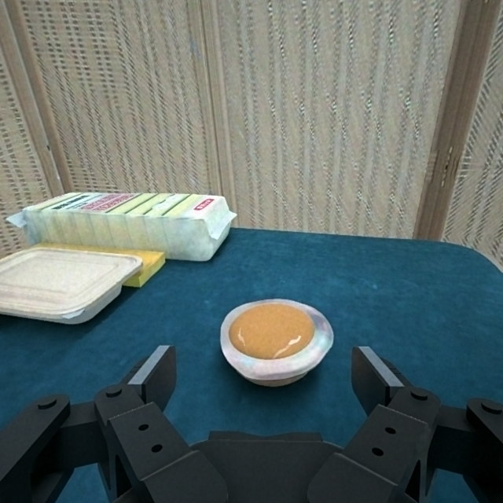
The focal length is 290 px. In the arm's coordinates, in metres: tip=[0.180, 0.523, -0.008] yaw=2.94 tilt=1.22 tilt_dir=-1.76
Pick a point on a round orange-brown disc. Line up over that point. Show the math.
Round orange-brown disc: pixel (247, 335)
Going straight down, the gripper lands at: (266, 453)
Offset right in the image ≈ -0.012 m
Offset up in the image ≈ 0.059 m
Image right, in the arm's axes = (cos(yaw), sin(yaw)) = (cos(2.94), sin(2.94)) = (-0.980, 0.200)
Image up, in the arm's axes = (-sin(yaw), cos(yaw)) = (-0.200, -0.980)
Move = offset right × image right + offset up × image up = -0.012 × (-0.980, 0.200) + 0.059 × (-0.200, -0.980) = (0.000, -0.060) m
Goal = tip + move = (0.180, 0.523) + (0.000, -0.060) = (0.180, 0.463) m
Length of the move = √(0.000² + (-0.060)²) = 0.060 m
Lined up before moving (within 0.02 m)? 0.060 ≥ 0.02, so no
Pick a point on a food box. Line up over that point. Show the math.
Food box: pixel (60, 295)
Going straight down, the gripper lands at: (266, 453)
Offset right in the image ≈ -0.209 m
Offset up in the image ≈ 0.137 m
Image right, in the arm's axes = (cos(yaw), sin(yaw)) = (cos(2.94), sin(2.94)) = (-0.980, 0.200)
Image up, in the arm's axes = (-sin(yaw), cos(yaw)) = (-0.200, -0.980)
Move = offset right × image right + offset up × image up = -0.209 × (-0.980, 0.200) + 0.137 × (-0.200, -0.980) = (0.177, -0.176) m
Goal = tip + move = (0.180, 0.523) + (0.177, -0.176) = (0.357, 0.347) m
Length of the move = √(0.177² + (-0.176)²) = 0.250 m
Lined up before moving (within 0.02 m)? 0.250 ≥ 0.02, so no
